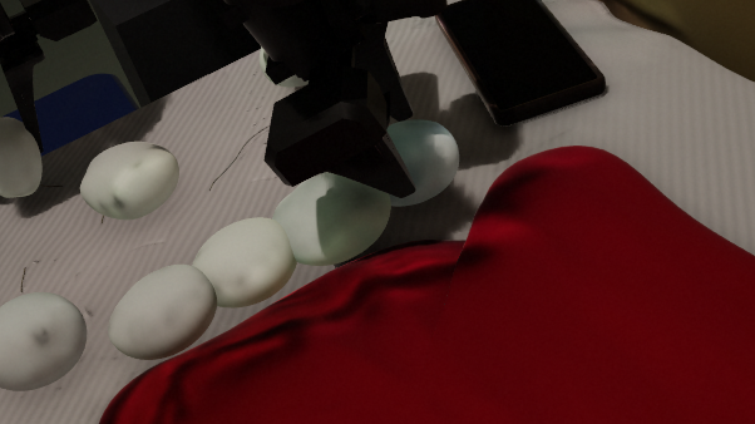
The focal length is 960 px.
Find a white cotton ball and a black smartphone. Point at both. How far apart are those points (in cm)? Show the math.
White cotton ball: at (9, 141), depth ~ 66.2 cm
Black smartphone: at (513, 85), depth ~ 63.7 cm
Offset in the image plane ~ 34.5 cm
Depth offset = 66.2 - 63.7 = 2.5 cm
Distance = sqrt(offset in the image plane**2 + depth offset**2) = sqrt(34.5**2 + 2.5**2) = 34.6 cm
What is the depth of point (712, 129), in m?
0.570
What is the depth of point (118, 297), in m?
0.586
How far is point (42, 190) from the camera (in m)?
0.706
